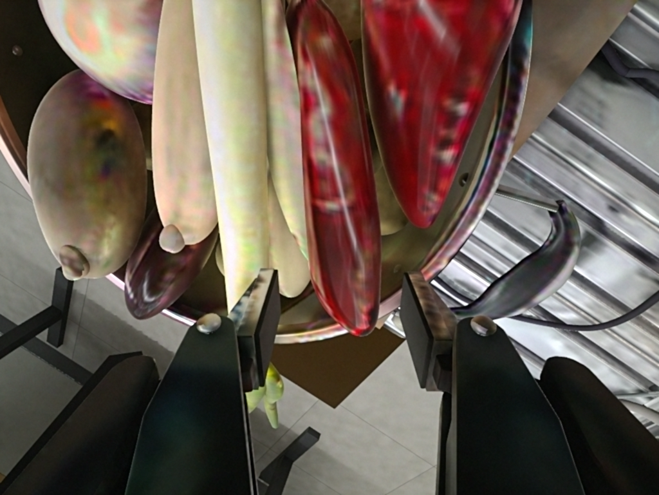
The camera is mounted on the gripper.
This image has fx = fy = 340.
camera to the red pepper at x=323, y=96 longer than camera to the dark cable at x=625, y=318? Return a boolean.
Answer:
False
Can you tell how far the long scallion at x=251, y=109 is from the camera?
Answer:
Seen from the camera, the long scallion at x=251, y=109 lies at a depth of 113 millimeters.
Need depth of the point at x=228, y=167 from the camera.
Answer:
The z-distance from the camera to the point at x=228, y=167 is 120 millimeters.
